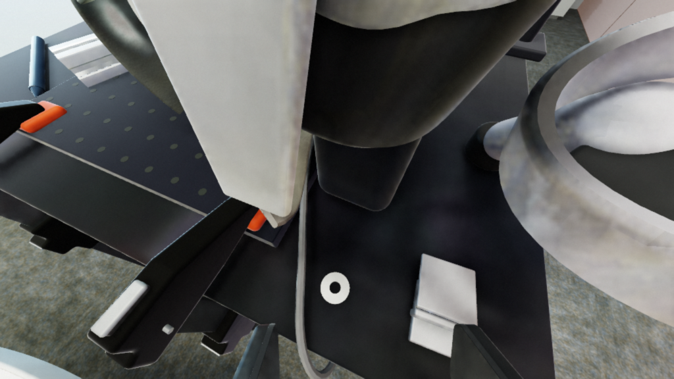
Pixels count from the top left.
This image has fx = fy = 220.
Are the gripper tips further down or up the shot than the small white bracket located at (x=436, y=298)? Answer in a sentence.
In the shot, the gripper tips appear further down.

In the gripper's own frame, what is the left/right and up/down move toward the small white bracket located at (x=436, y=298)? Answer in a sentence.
The sideways and vertical offset from the gripper's axis to the small white bracket located at (x=436, y=298) is 4.6 cm right and 1.8 cm down.

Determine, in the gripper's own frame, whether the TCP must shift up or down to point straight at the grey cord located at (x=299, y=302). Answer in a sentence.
In the gripper's frame, pointing straight at the grey cord located at (x=299, y=302) requires the gripper to move down.

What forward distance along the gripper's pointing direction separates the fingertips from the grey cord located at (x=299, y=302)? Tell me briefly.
4.6 cm forward.

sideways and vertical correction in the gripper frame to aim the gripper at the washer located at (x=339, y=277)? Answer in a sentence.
Aligning the claw with the washer located at (x=339, y=277) in the tool frame takes 0.7 cm left and 1.6 cm down.

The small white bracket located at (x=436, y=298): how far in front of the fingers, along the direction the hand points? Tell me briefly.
4.6 cm in the pointing direction.

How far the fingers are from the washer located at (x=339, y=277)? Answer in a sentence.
I'd put it at 6.5 cm.

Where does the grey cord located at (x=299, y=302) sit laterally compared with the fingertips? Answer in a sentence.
My estimate is 3.1 cm left.

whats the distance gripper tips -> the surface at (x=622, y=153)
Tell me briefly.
Roughly 10.9 cm.

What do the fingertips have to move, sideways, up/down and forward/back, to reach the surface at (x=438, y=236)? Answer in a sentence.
Move the gripper 6.3 cm right, 0.4 cm up and 8.3 cm forward.

